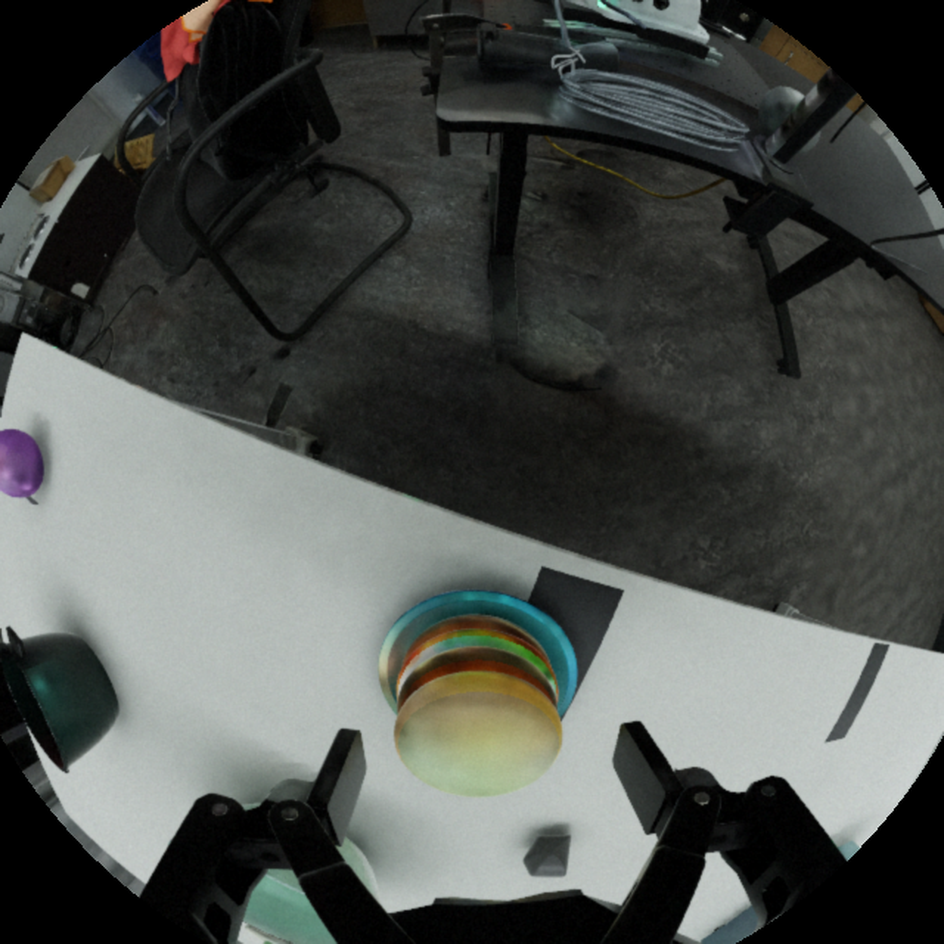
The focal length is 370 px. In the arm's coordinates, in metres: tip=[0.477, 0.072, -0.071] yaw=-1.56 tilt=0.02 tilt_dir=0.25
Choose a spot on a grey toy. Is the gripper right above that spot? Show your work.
Grey toy: pixel (543, 863)
Where the gripper would land: (490, 713)
Gap right in the picture ≈ 0.038 m
Gap up in the picture ≈ -0.156 m
Picture right, in the arm's axes = (cos(yaw), sin(yaw)) = (cos(-1.56), sin(-1.56)) = (0.011, -1.000)
Picture up, in the arm's axes = (-sin(yaw), cos(yaw)) = (1.000, 0.011)
Move = gap right × picture right + gap up × picture up = 0.038 × (0.011, -1.000) + (-0.156) × (1.000, 0.011) = (-0.156, -0.040) m
New position = tip + move = (0.477, 0.072) + (-0.156, -0.040) = (0.321, 0.032) m
Length of the move = √((-0.156)² + (-0.040)²) = 0.161 m
Lined up (within 0.02 m)? 0.161 ≥ 0.02, so no
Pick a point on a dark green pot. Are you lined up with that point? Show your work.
Dark green pot: pixel (109, 689)
Where the gripper would land: (490, 713)
Gap right in the picture ≈ -0.313 m
Gap up in the picture ≈ -0.090 m (measured in the arm's xy plane; from this camera angle, the point appears above the landing spot)
Picture right, in the arm's axes = (cos(yaw), sin(yaw)) = (cos(-1.56), sin(-1.56)) = (0.011, -1.000)
Picture up, in the arm's axes = (-sin(yaw), cos(yaw)) = (1.000, 0.011)
Move = gap right × picture right + gap up × picture up = -0.313 × (0.011, -1.000) + (-0.090) × (1.000, 0.011) = (-0.093, 0.312) m
New position = tip + move = (0.477, 0.072) + (-0.093, 0.312) = (0.384, 0.384) m
Length of the move = √((-0.093)² + 0.312²) = 0.326 m
Lined up (within 0.02 m)? 0.326 ≥ 0.02, so no
